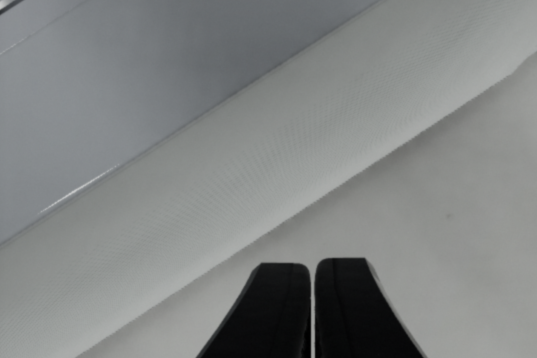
Input: With respect to the gripper, is point x=230, y=90 located on the left or on the right?
Output: left
Input: Looking at this photo, what's the depth of point x=230, y=90?
Output: 121 mm
Input: Determine the vertical component, in the gripper camera image, of point x=230, y=90's offset from the gripper's pointing line.
Output: 16 mm up
